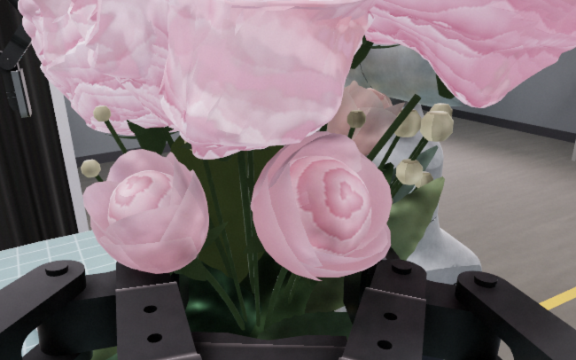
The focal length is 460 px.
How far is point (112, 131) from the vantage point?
0.124m

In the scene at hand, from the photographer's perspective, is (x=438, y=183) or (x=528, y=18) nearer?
(x=528, y=18)

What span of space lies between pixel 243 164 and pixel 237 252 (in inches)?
2.06

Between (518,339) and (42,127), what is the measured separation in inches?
64.50

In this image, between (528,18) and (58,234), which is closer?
(528,18)

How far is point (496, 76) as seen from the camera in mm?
84

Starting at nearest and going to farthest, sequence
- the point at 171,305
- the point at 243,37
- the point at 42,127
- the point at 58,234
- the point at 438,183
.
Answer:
the point at 243,37
the point at 171,305
the point at 438,183
the point at 42,127
the point at 58,234

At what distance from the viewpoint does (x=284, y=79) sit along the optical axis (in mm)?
64

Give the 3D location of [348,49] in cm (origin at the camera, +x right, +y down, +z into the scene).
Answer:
(1.0, -2.1, 7.5)

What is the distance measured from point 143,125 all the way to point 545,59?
4.15 inches

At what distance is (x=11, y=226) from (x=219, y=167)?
1566 mm

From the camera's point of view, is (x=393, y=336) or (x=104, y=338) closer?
(x=393, y=336)

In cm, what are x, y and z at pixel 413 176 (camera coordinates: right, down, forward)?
(3.9, -0.1, 14.3)

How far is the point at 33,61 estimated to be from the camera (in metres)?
1.413

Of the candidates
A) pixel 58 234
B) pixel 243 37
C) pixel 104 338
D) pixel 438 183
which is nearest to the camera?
pixel 243 37

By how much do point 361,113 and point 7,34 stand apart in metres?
1.551

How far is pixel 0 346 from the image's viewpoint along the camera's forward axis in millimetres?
82

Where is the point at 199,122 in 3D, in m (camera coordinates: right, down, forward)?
(-0.012, -0.008, 0.064)

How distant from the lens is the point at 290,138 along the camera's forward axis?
6.8 centimetres

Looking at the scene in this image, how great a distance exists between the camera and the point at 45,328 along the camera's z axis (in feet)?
0.336

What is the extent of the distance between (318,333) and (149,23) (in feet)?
0.349

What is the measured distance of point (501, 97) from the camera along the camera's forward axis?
0.302 ft

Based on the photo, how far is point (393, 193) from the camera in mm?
148
